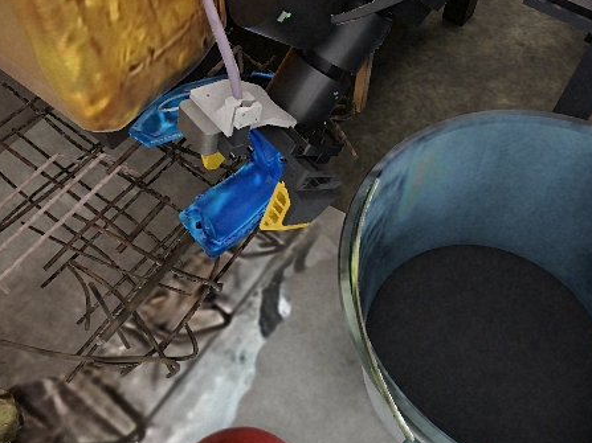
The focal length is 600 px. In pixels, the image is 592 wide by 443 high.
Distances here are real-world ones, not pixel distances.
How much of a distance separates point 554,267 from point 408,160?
25.3 centimetres

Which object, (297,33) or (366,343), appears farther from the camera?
(366,343)

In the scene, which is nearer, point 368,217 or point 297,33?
point 297,33

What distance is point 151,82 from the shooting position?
22.67 inches

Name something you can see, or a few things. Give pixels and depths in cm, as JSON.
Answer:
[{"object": "rusty metal wire rack", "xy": [131, 360], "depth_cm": 52.3}, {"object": "dark round bucket", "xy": [472, 364], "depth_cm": 64.4}]

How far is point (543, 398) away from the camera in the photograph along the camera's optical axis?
0.628 meters

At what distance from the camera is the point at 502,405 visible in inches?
24.55

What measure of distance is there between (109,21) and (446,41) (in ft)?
2.318

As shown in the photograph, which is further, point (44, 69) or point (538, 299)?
point (538, 299)

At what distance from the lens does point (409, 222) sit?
64.6 centimetres

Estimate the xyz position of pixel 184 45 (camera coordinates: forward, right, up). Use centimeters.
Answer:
(58.6, -11.1, 17.6)

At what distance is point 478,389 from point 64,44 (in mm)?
518

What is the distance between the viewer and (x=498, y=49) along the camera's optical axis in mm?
1030

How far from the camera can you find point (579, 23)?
662 mm

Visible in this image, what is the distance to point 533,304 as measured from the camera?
0.680 metres

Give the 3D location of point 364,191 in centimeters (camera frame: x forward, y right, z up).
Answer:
(52.3, 6.0, 2.7)

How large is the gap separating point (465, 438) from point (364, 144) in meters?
0.457

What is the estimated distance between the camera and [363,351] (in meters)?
0.450
